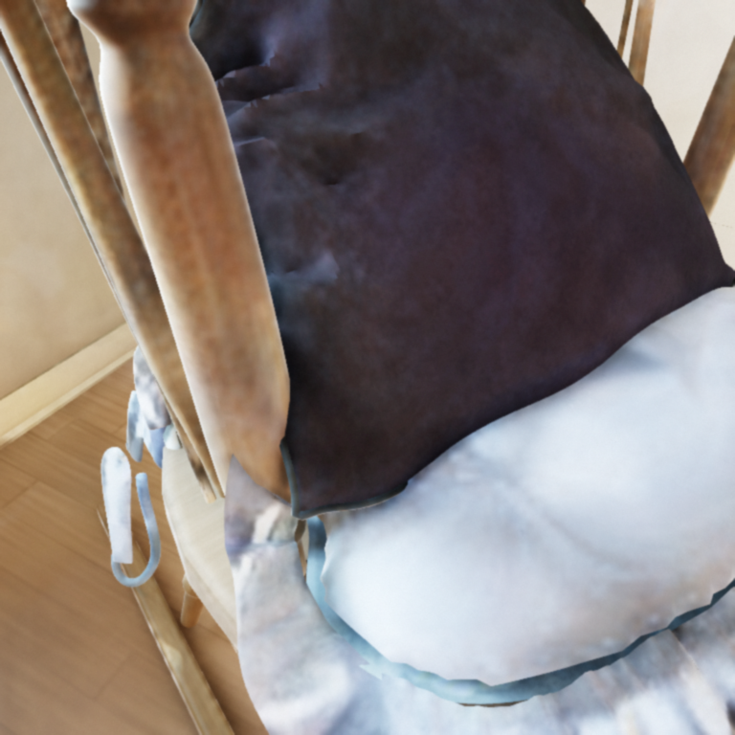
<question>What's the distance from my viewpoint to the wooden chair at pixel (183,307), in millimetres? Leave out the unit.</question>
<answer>175</answer>
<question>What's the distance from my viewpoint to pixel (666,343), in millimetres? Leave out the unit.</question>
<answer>321</answer>
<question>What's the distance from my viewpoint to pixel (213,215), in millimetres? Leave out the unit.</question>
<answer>159</answer>
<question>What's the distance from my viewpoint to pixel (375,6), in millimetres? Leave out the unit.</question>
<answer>250</answer>
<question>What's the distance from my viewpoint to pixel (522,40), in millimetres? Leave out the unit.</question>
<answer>284</answer>
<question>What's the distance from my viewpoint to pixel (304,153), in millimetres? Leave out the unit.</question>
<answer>244</answer>
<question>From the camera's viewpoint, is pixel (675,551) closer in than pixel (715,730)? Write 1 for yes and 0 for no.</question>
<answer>0</answer>
